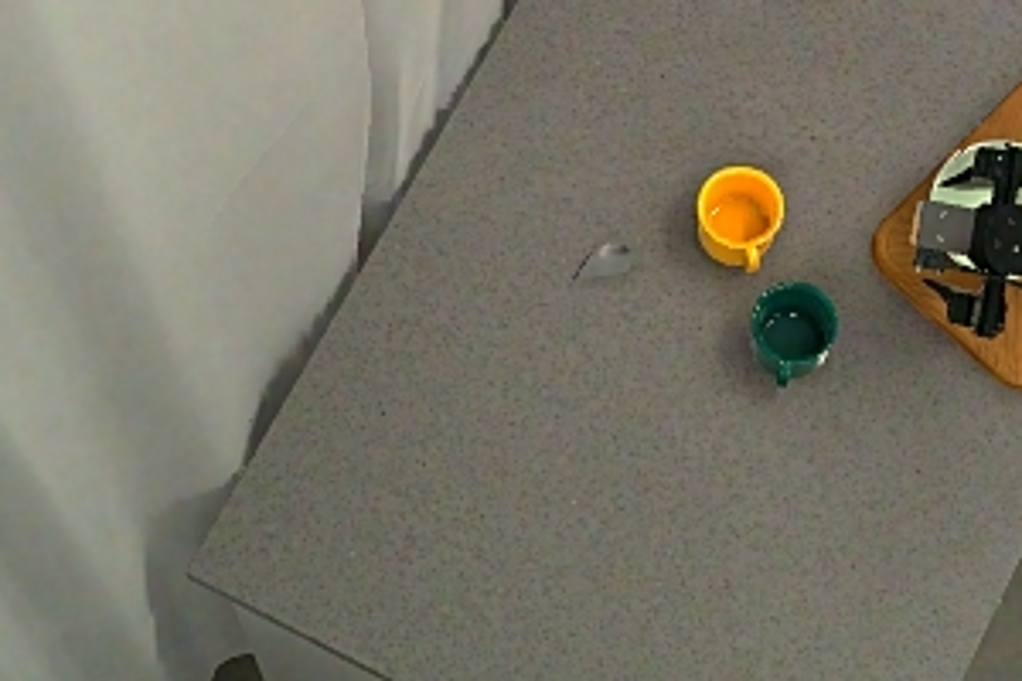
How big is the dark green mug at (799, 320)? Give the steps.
Physical size ≈ 9.0 cm
Opposite edges: (756, 363), (824, 296)
Size in pixels = √((824 - 756)² + (363 - 296)²) = 95 px
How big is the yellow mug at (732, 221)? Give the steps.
Physical size ≈ 9.3 cm
Opposite edges: (714, 258), (758, 170)
Size in pixels = √((758 - 714)² + (258 - 170)²) = 98 px
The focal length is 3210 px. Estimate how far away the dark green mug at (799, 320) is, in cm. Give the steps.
Depth = focal length × physical size / size in pixels = 3210 × 9.0 / 95 = 304.1 cm
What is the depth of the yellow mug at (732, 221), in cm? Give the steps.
Depth = focal length × physical size / size in pixels = 3210 × 9.3 / 98 = 304.6 cm
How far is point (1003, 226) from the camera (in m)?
2.731
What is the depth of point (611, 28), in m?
3.074
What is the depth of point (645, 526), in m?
2.903
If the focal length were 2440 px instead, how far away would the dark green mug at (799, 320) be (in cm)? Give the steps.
Depth = focal length × physical size / size in pixels = 2440 × 9.0 / 95 = 231.2 cm
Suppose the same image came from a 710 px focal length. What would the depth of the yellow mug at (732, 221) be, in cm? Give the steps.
Depth = focal length × physical size / size in pixels = 710 × 9.3 / 98 = 67.4 cm
